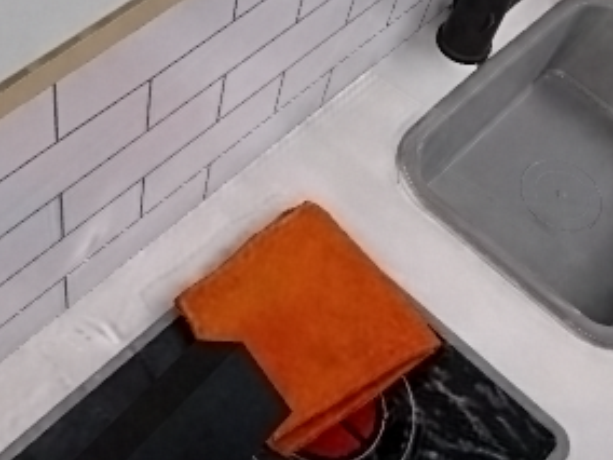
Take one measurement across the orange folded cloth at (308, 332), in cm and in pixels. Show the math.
Actual span: about 10.5 cm
Opposite edges: (242, 244), (363, 405)
Span in pixels = sqrt((363 - 242)^2 + (405 - 244)^2) = 201 px
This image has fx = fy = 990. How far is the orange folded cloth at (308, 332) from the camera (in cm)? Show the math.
Depth = focal length * actual span / span in pixels = 990 * 10.5 / 201 = 51.7 cm
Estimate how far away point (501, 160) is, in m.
0.679
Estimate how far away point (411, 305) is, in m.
0.523
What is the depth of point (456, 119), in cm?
61.8
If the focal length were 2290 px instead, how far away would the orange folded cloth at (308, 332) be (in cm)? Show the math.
Depth = focal length * actual span / span in pixels = 2290 * 10.5 / 201 = 119.6 cm
